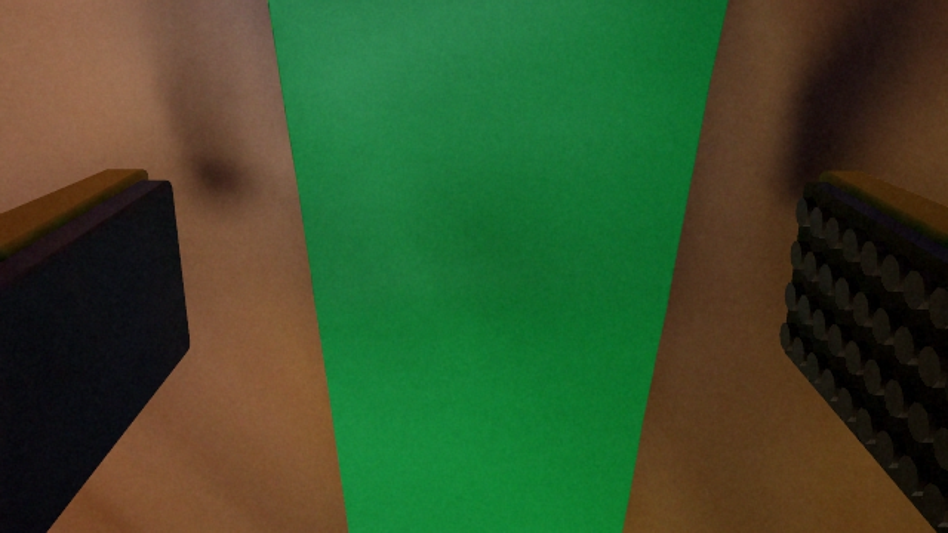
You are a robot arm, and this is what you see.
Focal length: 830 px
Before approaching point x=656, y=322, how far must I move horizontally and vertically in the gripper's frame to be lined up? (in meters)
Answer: Right by 0.025 meters and down by 0.016 meters
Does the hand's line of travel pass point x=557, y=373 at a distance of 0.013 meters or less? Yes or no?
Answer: No
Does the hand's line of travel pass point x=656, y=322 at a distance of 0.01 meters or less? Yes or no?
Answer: No
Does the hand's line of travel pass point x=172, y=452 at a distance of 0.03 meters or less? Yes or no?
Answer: No
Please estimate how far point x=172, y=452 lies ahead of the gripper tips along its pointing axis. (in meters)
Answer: About 0.027 meters
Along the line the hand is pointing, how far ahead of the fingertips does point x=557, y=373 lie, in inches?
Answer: About 0.7 inches
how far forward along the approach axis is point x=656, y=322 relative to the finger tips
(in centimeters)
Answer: About 1.4 centimeters
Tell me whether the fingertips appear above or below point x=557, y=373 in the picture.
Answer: Above
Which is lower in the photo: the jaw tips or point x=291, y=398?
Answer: Point x=291, y=398
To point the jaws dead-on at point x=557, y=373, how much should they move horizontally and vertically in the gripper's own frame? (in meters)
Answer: Right by 0.012 meters and down by 0.026 meters
